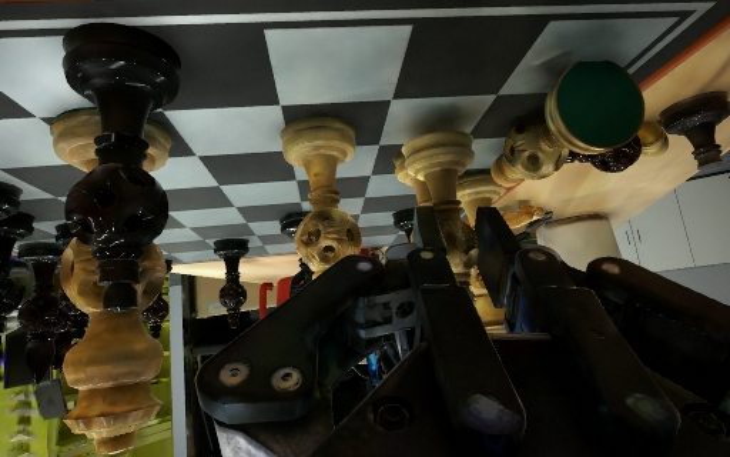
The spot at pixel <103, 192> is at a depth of 10.1 centimeters.
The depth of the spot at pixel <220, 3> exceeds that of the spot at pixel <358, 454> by 3.2 centimeters.
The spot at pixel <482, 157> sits 22.3 centimeters from the camera.
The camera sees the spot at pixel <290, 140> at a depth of 16.4 centimeters.
